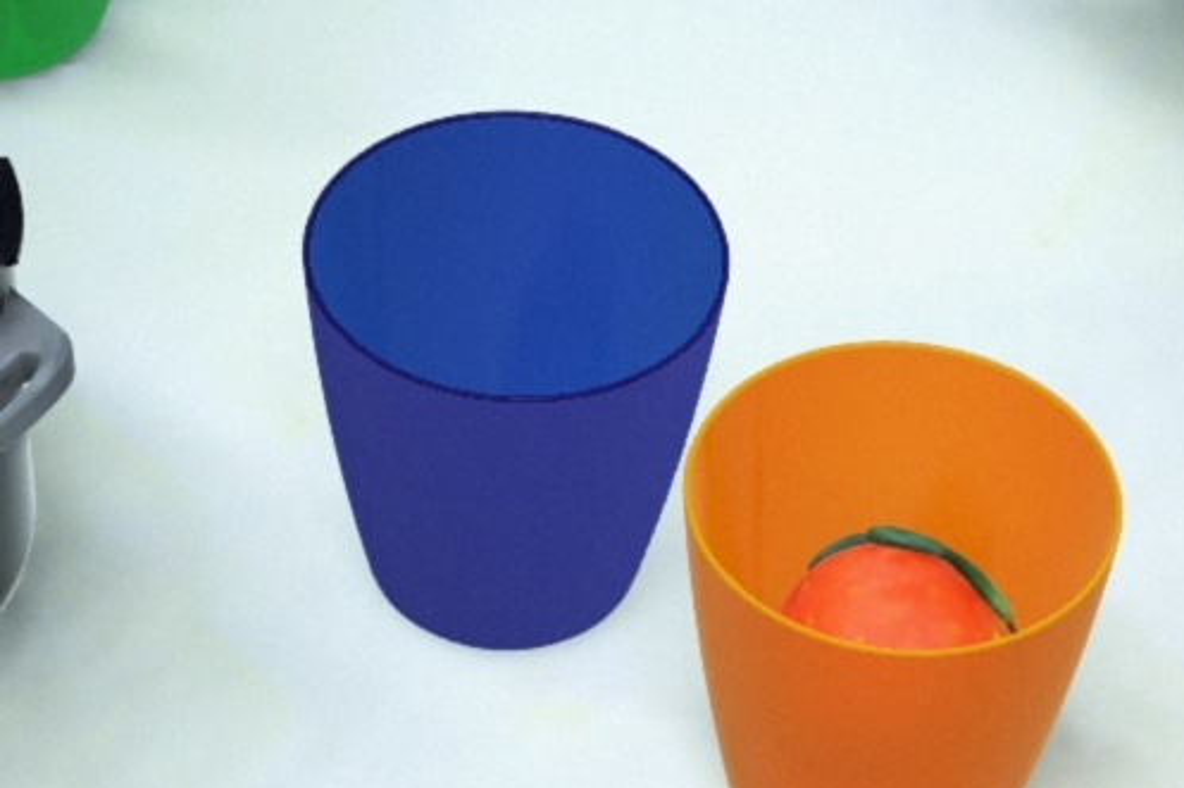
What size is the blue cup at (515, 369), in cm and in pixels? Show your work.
Actual size ≈ 10.1 cm
Endpoints: (515, 109), (515, 649)
Size in the image = 649 - 109 = 540 px
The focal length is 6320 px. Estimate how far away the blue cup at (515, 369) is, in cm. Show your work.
Distance = focal length · actual size / size in the image = 6320 · 10.1 / 540 = 118.2 cm
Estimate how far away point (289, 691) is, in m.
1.17
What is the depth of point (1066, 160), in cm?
129.6
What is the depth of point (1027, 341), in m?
1.26
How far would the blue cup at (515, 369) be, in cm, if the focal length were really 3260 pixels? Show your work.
Distance = focal length · actual size / size in the image = 3260 · 10.1 / 540 = 61.0 cm
